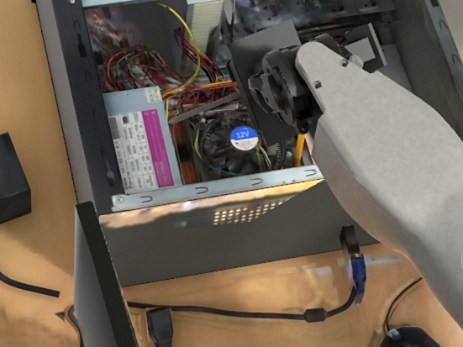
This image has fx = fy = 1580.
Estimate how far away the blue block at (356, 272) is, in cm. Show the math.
Real size ≈ 8.0 cm
Endpoints: (347, 225), (362, 299)
Apparent size = √((362 - 347)² + (299 - 225)²) = 76 px
Distance = focal length × real size / apparent size = 1580 × 8.0 / 76 = 166.3 cm
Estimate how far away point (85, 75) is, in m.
1.61
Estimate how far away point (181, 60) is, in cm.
177.7
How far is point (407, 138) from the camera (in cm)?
127.6
